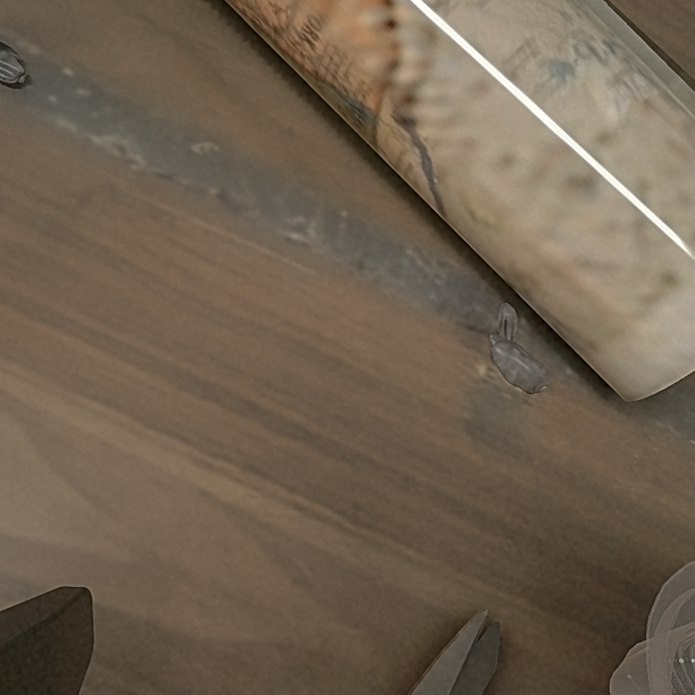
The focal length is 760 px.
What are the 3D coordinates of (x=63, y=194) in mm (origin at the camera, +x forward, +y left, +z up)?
(198, 74, 40)

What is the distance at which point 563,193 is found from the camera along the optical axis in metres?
0.18

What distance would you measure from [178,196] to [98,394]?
60 millimetres

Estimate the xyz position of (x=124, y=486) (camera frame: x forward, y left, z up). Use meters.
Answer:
(0.174, 0.052, -0.033)

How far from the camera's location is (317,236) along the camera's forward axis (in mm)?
215

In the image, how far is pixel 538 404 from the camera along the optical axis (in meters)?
0.21

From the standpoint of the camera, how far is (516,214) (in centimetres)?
18.8

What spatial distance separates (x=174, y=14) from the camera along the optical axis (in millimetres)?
230

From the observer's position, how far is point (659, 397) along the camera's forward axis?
22.8 centimetres

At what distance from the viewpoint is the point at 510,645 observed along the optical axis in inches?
7.32

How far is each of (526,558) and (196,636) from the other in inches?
3.40

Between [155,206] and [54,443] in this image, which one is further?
[155,206]

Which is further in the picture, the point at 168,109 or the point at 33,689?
the point at 168,109

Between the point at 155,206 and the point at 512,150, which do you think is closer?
the point at 512,150

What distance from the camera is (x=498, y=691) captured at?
7.12 inches

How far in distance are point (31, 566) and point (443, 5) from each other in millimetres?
157

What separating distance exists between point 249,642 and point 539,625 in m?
0.07

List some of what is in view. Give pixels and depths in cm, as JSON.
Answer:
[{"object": "rolled map", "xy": [654, 231], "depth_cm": 17.7}]
